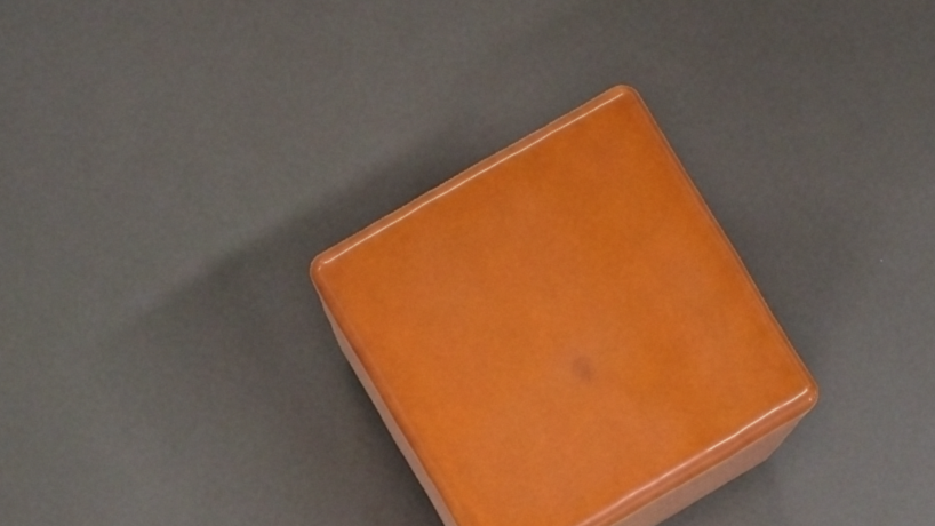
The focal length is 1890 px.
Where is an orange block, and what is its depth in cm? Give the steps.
Location: (583, 379)
Edge pixels: (462, 172), (667, 517)
Size in the image = √((667 − 462)² + (517 − 172)²) = 401 px
Actual size ≈ 5.5 cm
Distance from the camera = focal length × actual size / size in the image = 1890 × 5.5 / 401 = 25.9 cm
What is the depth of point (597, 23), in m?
0.297
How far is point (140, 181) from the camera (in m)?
0.294
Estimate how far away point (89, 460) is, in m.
0.290
